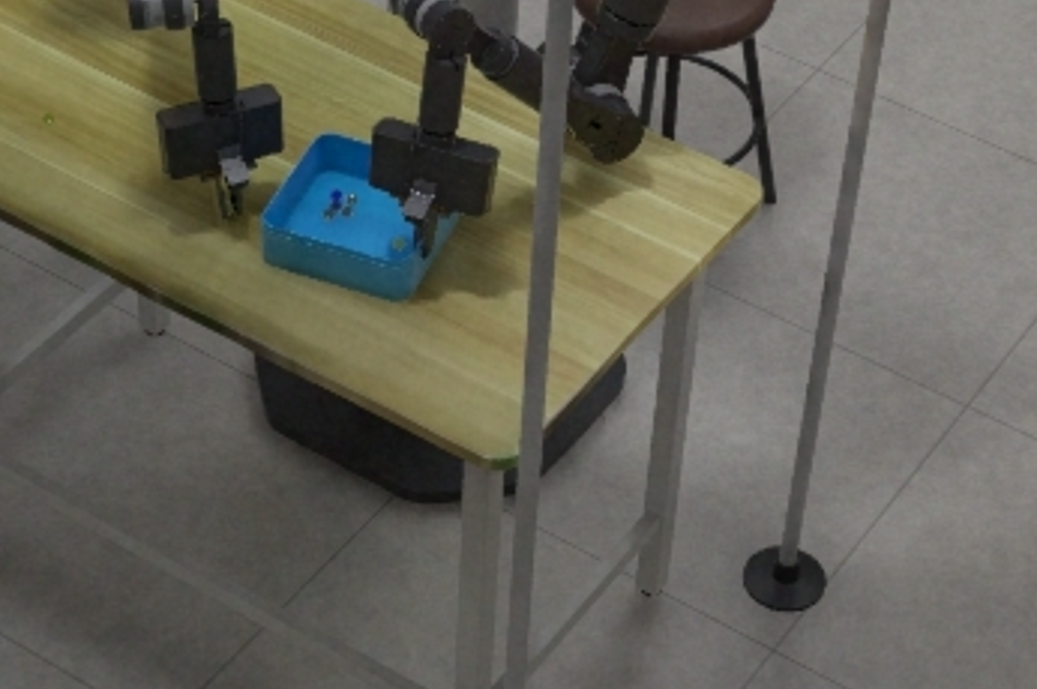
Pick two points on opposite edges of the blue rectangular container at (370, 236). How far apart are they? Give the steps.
Actual size: about 20.8 cm
Edge pixels: (284, 183), (425, 270)
Apparent size = sqrt((425 - 284)^2 + (270 - 183)^2) = 166 px
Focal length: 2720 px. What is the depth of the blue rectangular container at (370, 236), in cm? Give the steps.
Distance from the camera = focal length * actual size / apparent size = 2720 * 20.8 / 166 = 340.8 cm
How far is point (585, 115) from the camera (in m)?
3.268
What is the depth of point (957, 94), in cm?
477.1
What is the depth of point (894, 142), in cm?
466.2
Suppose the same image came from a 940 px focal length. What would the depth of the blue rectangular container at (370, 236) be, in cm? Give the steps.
Distance from the camera = focal length * actual size / apparent size = 940 * 20.8 / 166 = 117.8 cm
